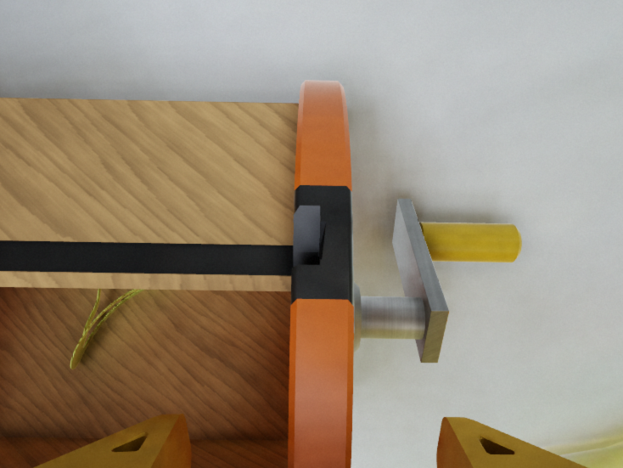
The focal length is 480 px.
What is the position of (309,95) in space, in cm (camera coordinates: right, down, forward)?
(0.0, -2.9, 10.2)

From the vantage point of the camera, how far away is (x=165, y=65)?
170 mm

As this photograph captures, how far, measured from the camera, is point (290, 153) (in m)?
0.10

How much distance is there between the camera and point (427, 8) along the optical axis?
0.16 meters

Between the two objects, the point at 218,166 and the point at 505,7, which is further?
the point at 505,7

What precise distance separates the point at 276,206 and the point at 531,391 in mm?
206

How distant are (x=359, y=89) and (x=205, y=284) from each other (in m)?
0.11

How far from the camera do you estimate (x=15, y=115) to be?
0.338 feet

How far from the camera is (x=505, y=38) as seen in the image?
0.17 metres

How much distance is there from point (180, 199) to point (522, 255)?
161 millimetres

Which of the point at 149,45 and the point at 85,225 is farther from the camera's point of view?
the point at 149,45

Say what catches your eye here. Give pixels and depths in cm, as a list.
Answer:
- yellow hair clip (76, 357): 17.7 cm

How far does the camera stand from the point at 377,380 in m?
0.24

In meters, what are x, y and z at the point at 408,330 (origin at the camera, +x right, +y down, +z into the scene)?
(0.027, 0.027, 0.134)

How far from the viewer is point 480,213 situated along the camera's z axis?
0.20 metres

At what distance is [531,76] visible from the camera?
0.17 meters

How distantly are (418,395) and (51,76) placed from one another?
21.2 centimetres

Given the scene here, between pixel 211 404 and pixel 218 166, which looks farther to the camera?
pixel 211 404
